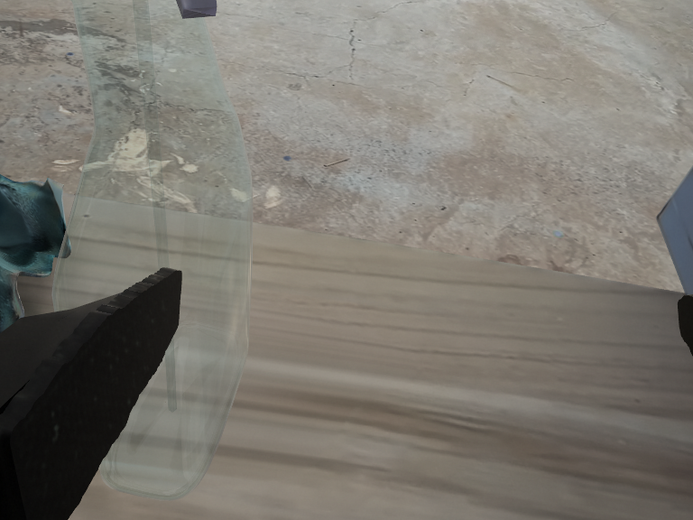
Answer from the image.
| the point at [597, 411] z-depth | 12.8 inches. |
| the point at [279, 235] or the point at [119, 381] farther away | The point at [279, 235]. |
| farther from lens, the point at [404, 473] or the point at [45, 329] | The point at [404, 473]. |
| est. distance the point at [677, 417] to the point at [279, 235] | 9.7 inches. |
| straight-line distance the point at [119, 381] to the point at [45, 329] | 0.5 inches. |
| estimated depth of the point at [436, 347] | 13.3 inches. |
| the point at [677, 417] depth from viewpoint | 13.0 inches. |
